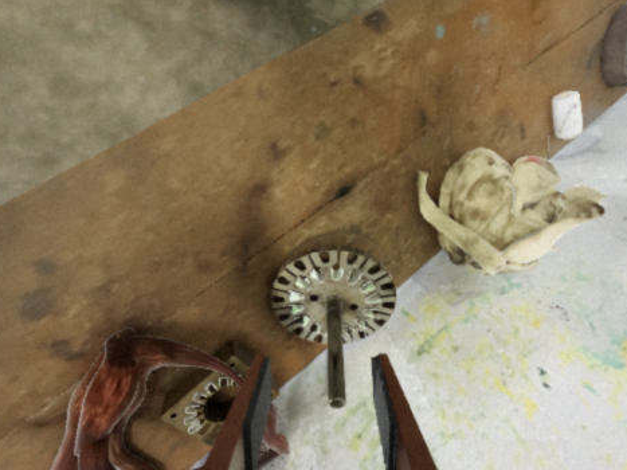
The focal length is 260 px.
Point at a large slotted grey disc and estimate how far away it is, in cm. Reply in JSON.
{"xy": [336, 302], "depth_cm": 27.7}
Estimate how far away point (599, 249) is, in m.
0.381
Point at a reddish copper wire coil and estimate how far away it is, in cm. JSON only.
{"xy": [91, 412], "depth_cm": 21.4}
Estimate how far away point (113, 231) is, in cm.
22.3
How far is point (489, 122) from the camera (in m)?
0.380
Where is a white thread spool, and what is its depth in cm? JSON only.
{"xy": [567, 100], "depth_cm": 40.1}
